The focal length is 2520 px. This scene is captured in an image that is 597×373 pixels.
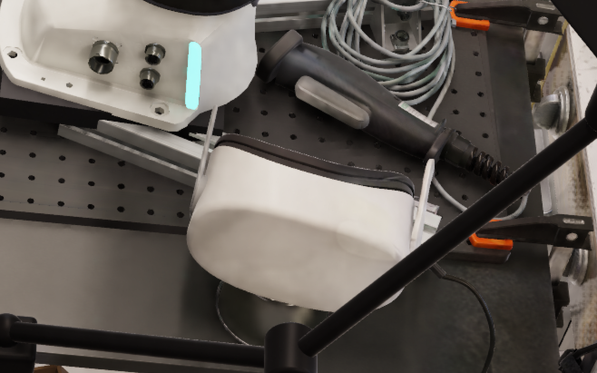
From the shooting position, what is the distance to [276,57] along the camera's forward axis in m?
2.197

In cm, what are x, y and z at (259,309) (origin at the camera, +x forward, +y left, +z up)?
(202.8, 3.2, -9.9)

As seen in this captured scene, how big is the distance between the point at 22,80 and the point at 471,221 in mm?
556

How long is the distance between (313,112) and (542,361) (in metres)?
0.309

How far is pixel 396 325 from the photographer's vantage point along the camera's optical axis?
210.1 centimetres

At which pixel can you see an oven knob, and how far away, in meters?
(552, 117), 2.578 meters

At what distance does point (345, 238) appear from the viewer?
1.939 meters

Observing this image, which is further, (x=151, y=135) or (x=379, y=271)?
(x=151, y=135)

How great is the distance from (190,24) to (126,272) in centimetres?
21.2

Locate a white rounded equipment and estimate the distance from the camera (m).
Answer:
(267, 246), 1.958 m

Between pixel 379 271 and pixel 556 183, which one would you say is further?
pixel 556 183

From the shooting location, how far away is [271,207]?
6.343 feet

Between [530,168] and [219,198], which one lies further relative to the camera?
[219,198]

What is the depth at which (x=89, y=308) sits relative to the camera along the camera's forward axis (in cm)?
205.1

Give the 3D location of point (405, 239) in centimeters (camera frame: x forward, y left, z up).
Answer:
(197.6, -8.4, -4.1)

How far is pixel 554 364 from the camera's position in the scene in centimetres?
210.7

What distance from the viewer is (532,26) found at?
233.2 centimetres

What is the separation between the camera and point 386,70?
2236mm

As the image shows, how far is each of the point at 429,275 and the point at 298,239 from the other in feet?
0.750

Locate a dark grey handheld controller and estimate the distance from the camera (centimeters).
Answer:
(337, 93), 219.9 centimeters
